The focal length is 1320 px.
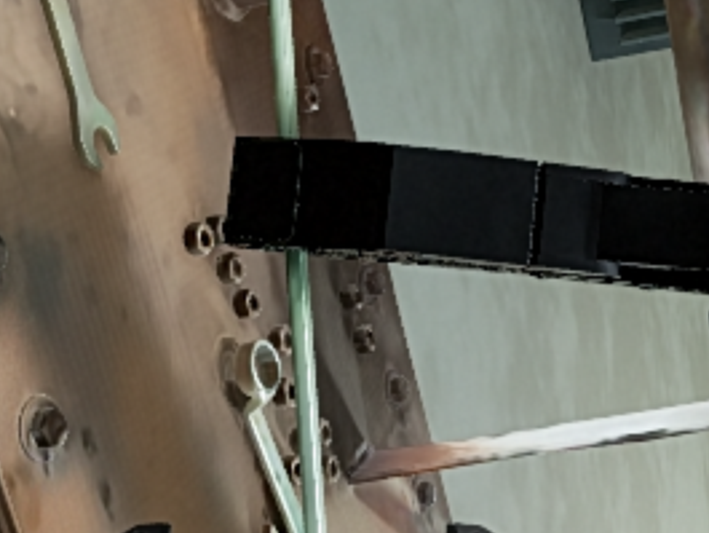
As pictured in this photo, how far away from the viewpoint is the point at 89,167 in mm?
546

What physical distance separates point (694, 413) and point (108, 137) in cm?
34.8

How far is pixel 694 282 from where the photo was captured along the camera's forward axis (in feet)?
1.060

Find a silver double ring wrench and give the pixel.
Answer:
(258,392)

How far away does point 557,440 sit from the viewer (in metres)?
0.717

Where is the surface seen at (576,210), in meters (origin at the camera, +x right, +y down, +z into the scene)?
(0.051, -0.013, 0.309)

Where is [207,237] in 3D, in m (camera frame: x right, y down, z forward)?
(-0.069, -0.014, 0.617)

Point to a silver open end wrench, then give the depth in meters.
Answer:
[76, 73], 0.538 meters

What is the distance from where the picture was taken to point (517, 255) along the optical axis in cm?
30.5

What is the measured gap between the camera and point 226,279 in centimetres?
63.4

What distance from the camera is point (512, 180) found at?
305 mm

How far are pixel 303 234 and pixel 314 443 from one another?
2.12 inches

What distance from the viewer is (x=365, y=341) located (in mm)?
764

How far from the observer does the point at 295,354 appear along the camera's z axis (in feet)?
1.083
